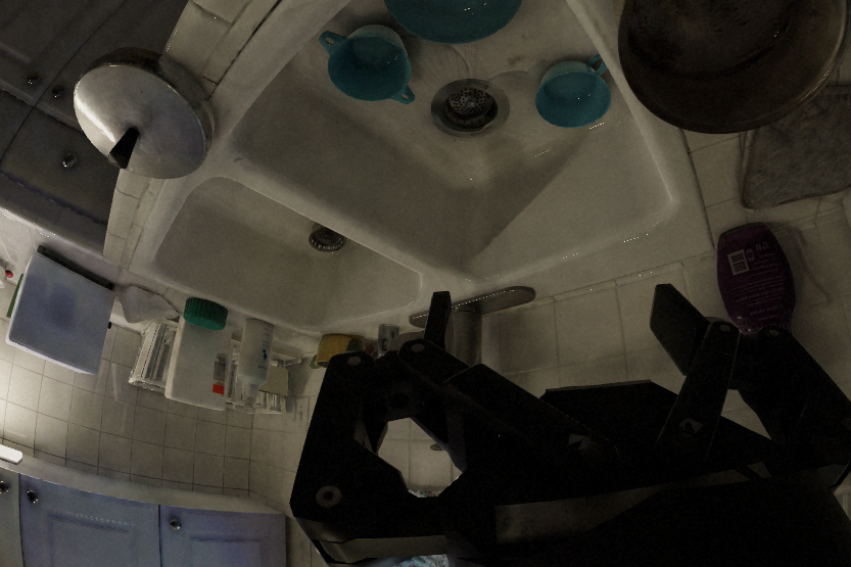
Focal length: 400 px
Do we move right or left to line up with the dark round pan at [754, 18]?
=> Right.
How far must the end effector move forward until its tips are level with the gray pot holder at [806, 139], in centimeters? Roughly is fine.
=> 15 centimeters.
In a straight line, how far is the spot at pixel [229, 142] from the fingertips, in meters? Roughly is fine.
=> 0.36 meters.
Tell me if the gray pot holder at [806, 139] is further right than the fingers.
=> Yep.
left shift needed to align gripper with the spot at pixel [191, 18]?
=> Yep.
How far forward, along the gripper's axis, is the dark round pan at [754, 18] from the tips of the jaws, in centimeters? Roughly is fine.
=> 9 centimeters.
